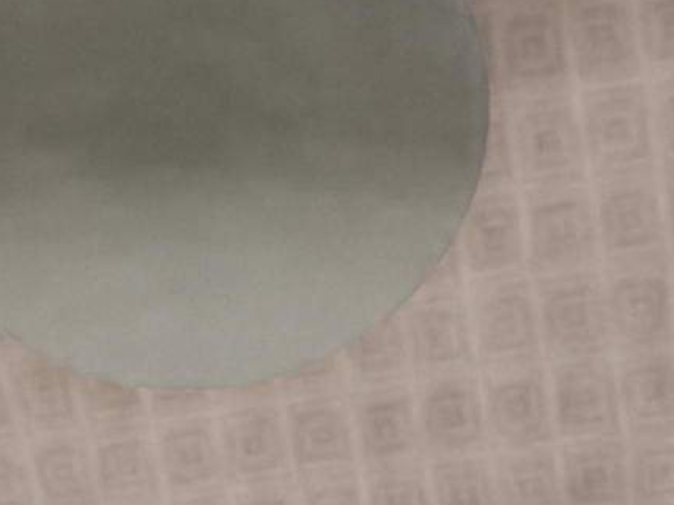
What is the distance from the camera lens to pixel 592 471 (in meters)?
0.27

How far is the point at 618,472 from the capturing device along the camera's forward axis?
267mm

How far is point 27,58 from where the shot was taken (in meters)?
0.18

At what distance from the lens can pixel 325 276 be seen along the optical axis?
0.19 metres

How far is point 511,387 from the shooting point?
0.26m

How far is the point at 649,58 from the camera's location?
245 mm

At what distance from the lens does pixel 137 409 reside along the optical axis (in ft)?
0.85

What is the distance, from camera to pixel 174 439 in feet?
0.85

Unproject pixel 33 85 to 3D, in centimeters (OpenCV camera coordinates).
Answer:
(-2.5, -1.4, 18.2)

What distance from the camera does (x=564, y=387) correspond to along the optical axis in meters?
0.26
